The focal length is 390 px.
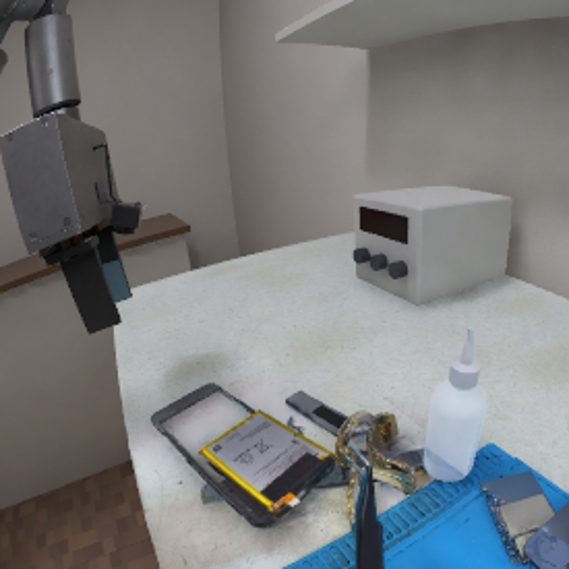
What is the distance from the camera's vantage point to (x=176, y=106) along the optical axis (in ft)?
5.20

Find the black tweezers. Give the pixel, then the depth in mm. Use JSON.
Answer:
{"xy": [373, 545], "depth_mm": 117}

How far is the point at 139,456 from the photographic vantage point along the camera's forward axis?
11.21 inches

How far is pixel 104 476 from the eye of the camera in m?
1.40

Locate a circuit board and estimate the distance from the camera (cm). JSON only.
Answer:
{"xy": [518, 495], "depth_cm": 18.8}

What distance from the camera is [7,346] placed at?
3.774 ft

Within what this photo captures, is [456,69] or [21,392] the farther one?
[21,392]

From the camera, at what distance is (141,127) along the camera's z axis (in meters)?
1.55

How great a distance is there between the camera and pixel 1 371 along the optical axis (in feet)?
3.78

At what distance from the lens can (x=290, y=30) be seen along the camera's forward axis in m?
0.60

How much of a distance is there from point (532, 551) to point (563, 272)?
46.2 centimetres

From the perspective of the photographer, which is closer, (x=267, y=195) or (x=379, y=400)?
(x=379, y=400)

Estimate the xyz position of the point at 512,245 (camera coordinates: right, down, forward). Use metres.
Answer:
(0.362, -0.075, 0.552)

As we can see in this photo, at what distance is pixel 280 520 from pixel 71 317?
1.28m

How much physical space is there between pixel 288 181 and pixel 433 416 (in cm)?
112.0

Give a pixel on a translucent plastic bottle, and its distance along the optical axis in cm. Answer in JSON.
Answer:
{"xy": [450, 404], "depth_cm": 19.5}

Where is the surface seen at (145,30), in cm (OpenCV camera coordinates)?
(-64.8, -112.3, 140.6)

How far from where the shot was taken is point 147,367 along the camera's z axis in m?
0.42

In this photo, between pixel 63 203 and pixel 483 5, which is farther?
pixel 483 5

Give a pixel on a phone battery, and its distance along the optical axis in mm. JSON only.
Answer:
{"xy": [253, 454], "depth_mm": 254}

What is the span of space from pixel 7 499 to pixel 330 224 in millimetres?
1734
